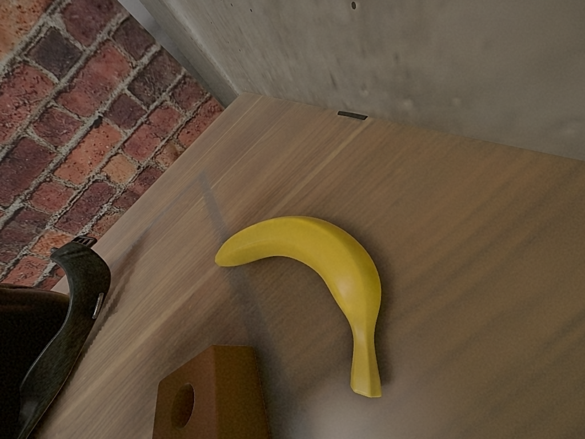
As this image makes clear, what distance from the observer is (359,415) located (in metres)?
0.101

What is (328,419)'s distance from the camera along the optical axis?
0.107 meters

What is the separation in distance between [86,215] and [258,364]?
2.451 feet

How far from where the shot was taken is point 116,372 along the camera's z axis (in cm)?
22.9

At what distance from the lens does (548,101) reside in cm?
9.8

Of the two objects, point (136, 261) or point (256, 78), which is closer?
point (136, 261)

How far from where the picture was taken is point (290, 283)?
163mm

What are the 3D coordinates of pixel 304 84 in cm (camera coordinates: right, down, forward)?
(1.7, -19.2, 27.3)

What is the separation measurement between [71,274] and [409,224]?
0.464m

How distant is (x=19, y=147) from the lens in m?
0.457

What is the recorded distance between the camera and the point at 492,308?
0.095 meters

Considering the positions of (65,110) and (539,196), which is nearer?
(539,196)

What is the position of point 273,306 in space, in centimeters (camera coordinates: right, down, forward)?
(-1.6, 7.3, 16.0)

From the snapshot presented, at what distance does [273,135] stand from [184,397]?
32.5 cm

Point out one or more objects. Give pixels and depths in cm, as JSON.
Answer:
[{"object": "yellow banana", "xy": [359, 295], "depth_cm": 10.4}]

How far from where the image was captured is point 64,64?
434 millimetres

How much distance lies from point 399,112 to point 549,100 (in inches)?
3.70

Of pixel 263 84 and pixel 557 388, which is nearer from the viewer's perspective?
pixel 557 388
